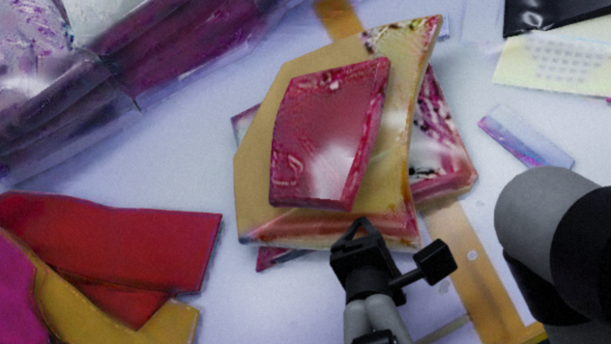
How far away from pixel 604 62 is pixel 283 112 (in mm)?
437

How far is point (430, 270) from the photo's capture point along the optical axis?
3.485ft

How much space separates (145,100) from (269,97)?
274 mm

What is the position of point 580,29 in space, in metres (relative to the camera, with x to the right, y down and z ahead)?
(0.377, -0.196, 1.219)

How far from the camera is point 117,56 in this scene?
56.20 inches

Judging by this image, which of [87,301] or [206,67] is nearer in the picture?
[87,301]

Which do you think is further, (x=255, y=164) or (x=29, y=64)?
(x=29, y=64)

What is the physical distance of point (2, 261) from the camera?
4.375ft

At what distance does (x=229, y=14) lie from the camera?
4.712 feet

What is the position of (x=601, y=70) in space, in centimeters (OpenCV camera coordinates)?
(39.3, -13.5, 117.7)

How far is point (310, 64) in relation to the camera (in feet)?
4.254

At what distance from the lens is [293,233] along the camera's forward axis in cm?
120.8

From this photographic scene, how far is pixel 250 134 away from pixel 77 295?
1.132 ft

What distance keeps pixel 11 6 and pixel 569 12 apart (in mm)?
884

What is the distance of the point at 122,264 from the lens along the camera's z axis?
1.317 meters

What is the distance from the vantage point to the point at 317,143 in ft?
3.887

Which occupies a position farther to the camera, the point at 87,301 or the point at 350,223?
the point at 87,301
